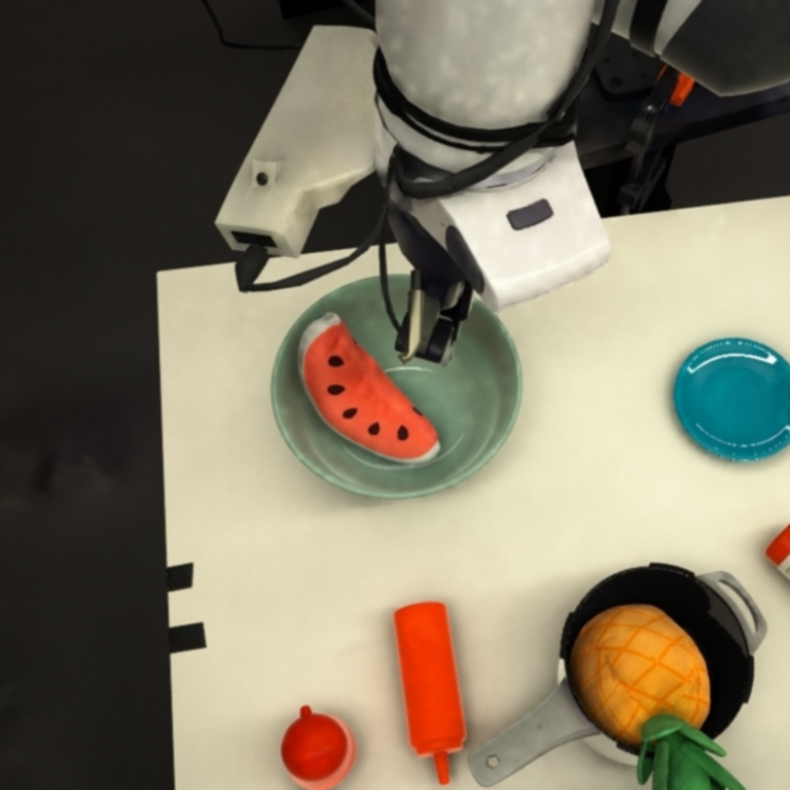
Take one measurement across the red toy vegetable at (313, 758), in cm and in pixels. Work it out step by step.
True size ≈ 4.8 cm
Opposite edges: (300, 785), (334, 717)
Size in the image = √((334 - 300)² + (785 - 717)²) = 76 px
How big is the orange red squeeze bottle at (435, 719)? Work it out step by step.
True size ≈ 11.4 cm
Opposite edges: (419, 602), (444, 784)
Size in the image = √((444 - 419)² + (784 - 602)²) = 184 px
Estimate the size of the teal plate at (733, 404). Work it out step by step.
True size ≈ 9.9 cm
Opposite edges: (692, 352), (785, 446)
Size in the image = √((785 - 692)² + (446 - 352)²) = 132 px
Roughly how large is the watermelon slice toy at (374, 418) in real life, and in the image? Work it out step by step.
True size ≈ 12.3 cm
Opposite edges: (302, 335), (414, 464)
Size in the image = √((414 - 302)² + (464 - 335)²) = 171 px
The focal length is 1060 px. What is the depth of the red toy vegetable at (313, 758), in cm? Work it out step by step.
Depth = focal length · true size / size in the image = 1060 · 4.8 / 76 = 66.9 cm
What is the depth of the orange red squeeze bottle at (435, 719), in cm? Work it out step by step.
Depth = focal length · true size / size in the image = 1060 · 11.4 / 184 = 65.7 cm
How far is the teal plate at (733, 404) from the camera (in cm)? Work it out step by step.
Depth = focal length · true size / size in the image = 1060 · 9.9 / 132 = 79.5 cm
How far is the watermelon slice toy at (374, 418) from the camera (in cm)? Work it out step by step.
Depth = focal length · true size / size in the image = 1060 · 12.3 / 171 = 76.2 cm
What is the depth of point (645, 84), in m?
0.919
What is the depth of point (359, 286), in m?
0.738
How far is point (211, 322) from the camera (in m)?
0.819
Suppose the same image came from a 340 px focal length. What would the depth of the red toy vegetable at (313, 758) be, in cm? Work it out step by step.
Depth = focal length · true size / size in the image = 340 · 4.8 / 76 = 21.5 cm
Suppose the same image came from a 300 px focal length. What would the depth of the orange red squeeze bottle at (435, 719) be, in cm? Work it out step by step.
Depth = focal length · true size / size in the image = 300 · 11.4 / 184 = 18.6 cm
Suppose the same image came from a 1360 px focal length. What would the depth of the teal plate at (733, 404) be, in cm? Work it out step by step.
Depth = focal length · true size / size in the image = 1360 · 9.9 / 132 = 102.0 cm
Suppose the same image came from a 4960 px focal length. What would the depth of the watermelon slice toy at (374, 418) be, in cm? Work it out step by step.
Depth = focal length · true size / size in the image = 4960 · 12.3 / 171 = 356.8 cm
